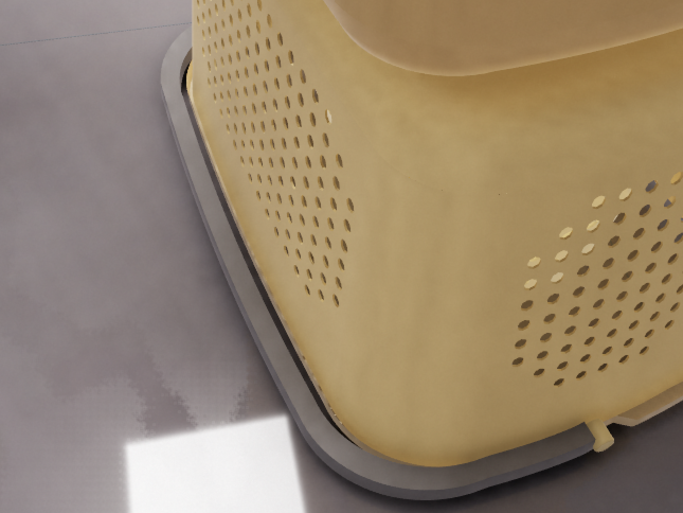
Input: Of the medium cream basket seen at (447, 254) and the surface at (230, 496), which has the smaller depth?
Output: medium cream basket seen at (447, 254)
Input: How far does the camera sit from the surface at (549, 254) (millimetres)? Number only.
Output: 314
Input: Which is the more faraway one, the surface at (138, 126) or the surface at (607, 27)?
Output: surface at (138, 126)
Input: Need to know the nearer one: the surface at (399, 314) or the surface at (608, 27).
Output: surface at (608, 27)
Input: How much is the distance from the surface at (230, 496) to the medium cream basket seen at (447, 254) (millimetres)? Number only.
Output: 161
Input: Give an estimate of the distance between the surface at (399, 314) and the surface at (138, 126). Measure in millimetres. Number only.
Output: 263
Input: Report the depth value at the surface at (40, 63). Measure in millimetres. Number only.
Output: 568
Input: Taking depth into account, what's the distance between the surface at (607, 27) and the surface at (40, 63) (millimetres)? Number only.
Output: 414
